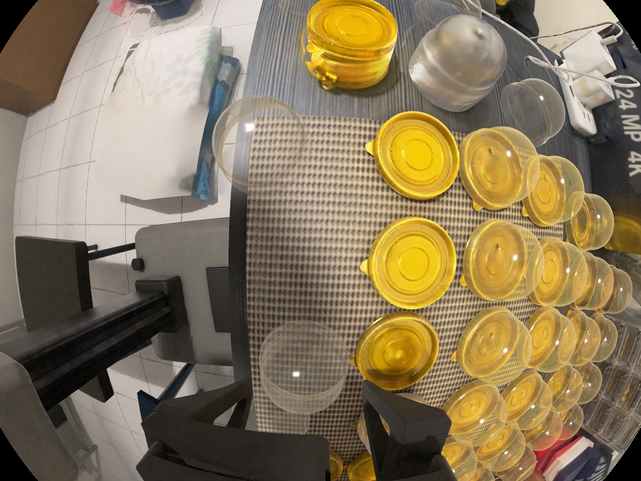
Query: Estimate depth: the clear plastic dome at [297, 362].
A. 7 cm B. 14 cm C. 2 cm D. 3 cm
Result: B.
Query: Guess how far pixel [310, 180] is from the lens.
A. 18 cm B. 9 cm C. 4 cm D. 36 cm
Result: A.
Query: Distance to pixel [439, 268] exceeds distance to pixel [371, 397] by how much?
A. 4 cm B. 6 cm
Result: B.
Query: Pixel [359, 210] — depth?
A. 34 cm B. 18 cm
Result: B.
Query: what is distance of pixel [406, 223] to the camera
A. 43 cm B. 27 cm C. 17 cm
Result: C.
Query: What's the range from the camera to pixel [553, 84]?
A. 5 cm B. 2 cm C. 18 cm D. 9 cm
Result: C.
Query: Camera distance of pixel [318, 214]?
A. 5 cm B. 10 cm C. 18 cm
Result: C.
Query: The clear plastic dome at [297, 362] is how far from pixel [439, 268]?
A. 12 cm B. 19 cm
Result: A.
